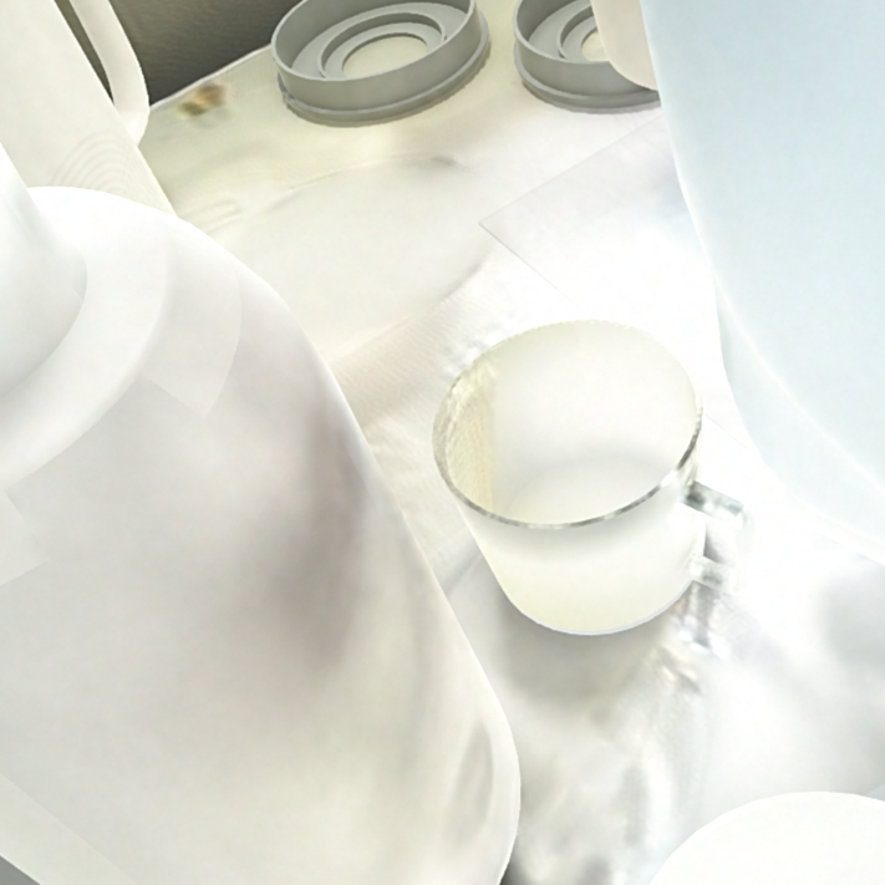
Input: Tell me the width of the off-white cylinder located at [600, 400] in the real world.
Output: Close to 82 mm.
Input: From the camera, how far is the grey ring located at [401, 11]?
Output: The grey ring located at [401, 11] sits about 709 mm away.
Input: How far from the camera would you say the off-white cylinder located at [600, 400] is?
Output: Close to 428 mm.
